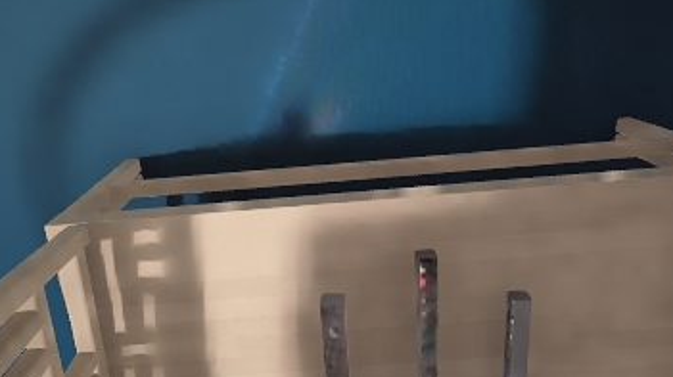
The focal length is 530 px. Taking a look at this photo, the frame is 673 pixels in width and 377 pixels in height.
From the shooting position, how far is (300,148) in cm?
14.6

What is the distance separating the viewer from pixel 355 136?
0.146 metres

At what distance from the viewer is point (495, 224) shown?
0.330 feet

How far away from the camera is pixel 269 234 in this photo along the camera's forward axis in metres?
0.098

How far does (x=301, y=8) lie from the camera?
0.135 metres

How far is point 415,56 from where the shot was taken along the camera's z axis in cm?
14.1

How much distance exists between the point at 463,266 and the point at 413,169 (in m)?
0.029

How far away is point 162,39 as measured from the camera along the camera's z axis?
13.5 cm

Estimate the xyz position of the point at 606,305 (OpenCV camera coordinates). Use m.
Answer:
(0.053, 0.023, 0.107)

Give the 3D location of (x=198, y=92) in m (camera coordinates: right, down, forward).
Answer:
(-0.037, -0.025, 0.140)

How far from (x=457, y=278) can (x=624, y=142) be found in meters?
0.054

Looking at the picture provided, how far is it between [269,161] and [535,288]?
0.249 ft

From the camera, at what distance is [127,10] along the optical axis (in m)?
0.133

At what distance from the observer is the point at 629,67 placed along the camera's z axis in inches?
5.71

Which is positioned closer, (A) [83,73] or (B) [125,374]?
(B) [125,374]

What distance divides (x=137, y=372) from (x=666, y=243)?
0.351ft

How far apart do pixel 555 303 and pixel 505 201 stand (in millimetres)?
25

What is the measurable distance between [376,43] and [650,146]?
0.068 m

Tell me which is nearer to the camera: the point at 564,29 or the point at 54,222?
the point at 54,222

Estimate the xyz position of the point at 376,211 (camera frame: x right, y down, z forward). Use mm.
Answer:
(7, 4, 98)
